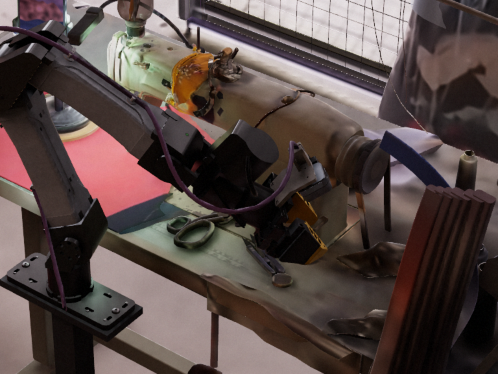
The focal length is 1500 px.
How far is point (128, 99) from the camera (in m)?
1.975
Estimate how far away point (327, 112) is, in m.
2.233
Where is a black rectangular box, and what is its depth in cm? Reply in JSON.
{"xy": [83, 24], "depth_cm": 232.3}
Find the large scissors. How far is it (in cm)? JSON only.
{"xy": [214, 215], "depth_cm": 235.6}
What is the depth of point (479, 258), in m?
2.068
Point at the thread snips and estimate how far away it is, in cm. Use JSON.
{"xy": [283, 277], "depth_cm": 223.8}
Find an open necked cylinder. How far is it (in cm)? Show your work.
Position in the image: (467, 160)
Endpoints: (457, 168), (476, 172)
Size in the image = sqrt((476 - 457)^2 + (172 - 168)^2) = 19 px
Real size ≈ 2.9 cm
Depth = focal length * real size / size in the image = 1500 * 2.9 / 19 = 228.9 cm
